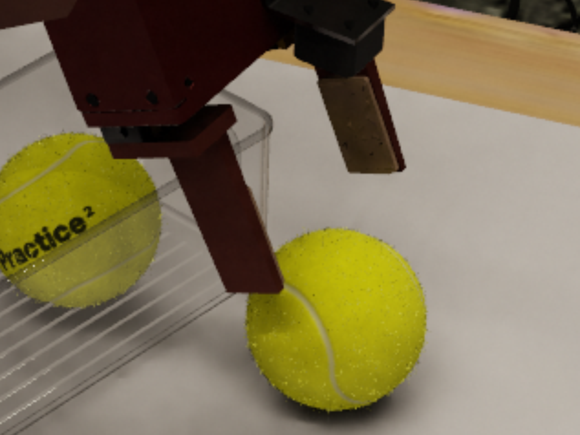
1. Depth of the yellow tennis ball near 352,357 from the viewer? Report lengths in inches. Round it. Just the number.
38
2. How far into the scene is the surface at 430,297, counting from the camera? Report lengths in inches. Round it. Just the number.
42
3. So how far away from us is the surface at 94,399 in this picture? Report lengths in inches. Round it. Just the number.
40
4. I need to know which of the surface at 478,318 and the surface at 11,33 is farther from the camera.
surface at 11,33
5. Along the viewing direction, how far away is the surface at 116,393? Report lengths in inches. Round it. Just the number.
40
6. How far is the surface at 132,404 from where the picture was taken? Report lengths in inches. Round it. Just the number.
40
